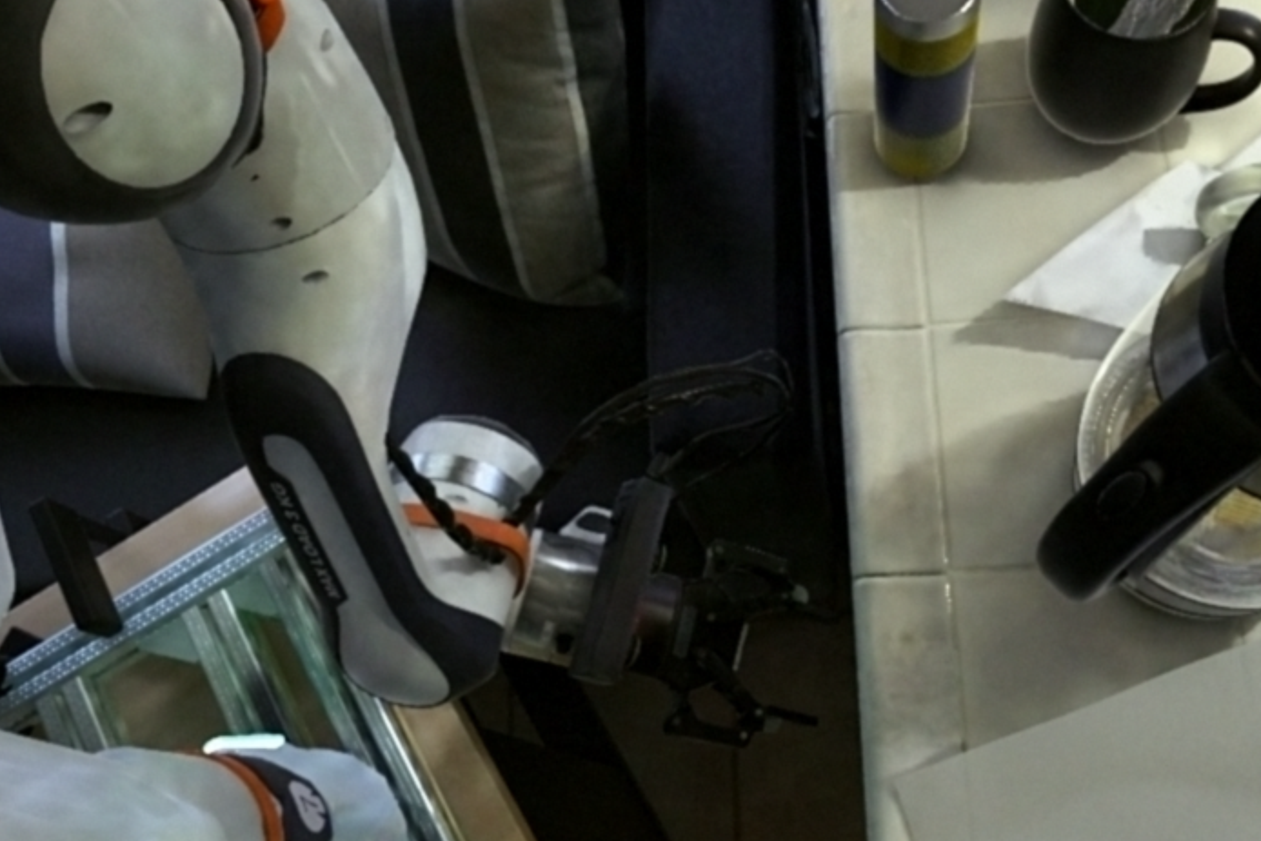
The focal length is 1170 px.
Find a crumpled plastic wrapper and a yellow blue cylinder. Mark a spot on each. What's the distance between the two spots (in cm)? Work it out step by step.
Crumpled plastic wrapper: at (1158, 2), depth ≈ 62.4 cm
Yellow blue cylinder: at (927, 46), depth ≈ 61.8 cm
Gap in the image plane ≈ 12.6 cm
Depth gap = 62.4 - 61.8 = 0.6 cm
Total distance = √(gap in the image plane² + depth gap²) = √(12.6² + 0.6²) = 12.6 cm
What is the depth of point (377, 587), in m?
0.609
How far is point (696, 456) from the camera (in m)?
1.058
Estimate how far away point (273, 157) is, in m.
0.468
